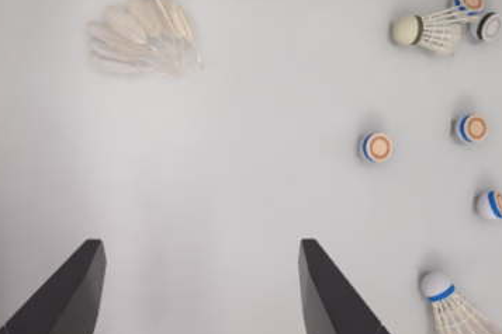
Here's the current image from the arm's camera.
### The cream shuttlecock at [409, 34] is on the left or the right of the end effector?
right

### What is the forward (approach-axis) distance from the jaw tips to the cream shuttlecock at [409, 34]? Measure in m.
Still 0.317 m.

### In this wrist-cam shot, is the spot at [68, 135] on the left or the right side of the fingers?
Left, judging by the image.

### How far off is the spot at [11, 34] from the hand's fingertips? Measure in m.
Estimated at 0.310 m.

### What distance along the pointing axis separates the jaws from the spot at [68, 135]? Measure in m.
0.225 m more.

